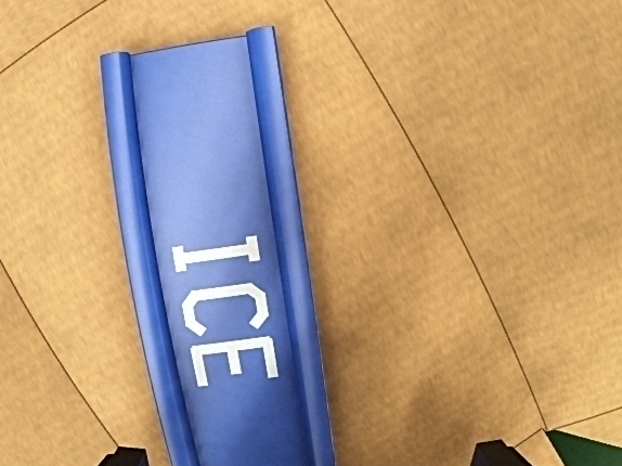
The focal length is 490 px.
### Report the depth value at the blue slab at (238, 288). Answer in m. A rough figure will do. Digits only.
0.17

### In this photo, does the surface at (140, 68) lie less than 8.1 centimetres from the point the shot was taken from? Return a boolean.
false

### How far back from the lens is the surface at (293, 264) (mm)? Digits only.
164

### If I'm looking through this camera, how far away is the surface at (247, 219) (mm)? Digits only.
167

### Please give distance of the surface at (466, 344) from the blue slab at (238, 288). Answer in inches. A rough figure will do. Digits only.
4

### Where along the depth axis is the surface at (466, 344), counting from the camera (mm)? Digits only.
189

